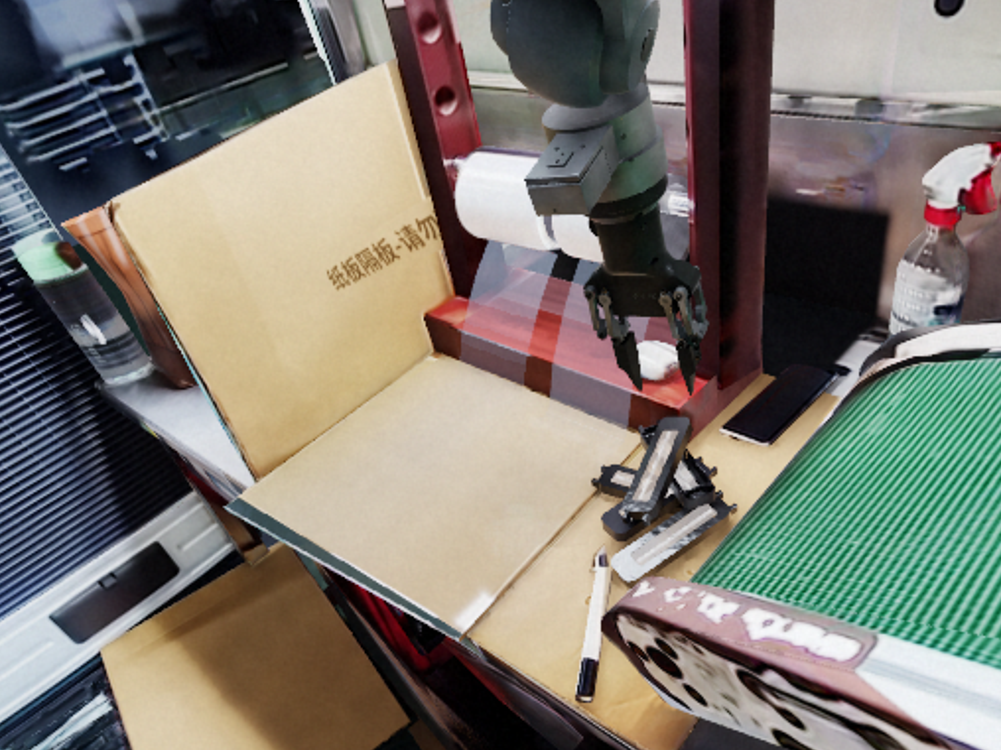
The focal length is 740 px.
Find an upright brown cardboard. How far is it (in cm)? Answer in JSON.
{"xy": [294, 343], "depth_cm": 81.1}
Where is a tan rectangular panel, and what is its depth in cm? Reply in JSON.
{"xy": [420, 567], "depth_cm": 68.4}
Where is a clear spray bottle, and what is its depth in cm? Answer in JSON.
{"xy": [936, 249], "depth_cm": 69.6}
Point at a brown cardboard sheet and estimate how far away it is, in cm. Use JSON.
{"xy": [284, 725], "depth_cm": 105.3}
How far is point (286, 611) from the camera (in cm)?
121.4
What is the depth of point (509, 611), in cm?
63.7
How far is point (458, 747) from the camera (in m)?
1.237
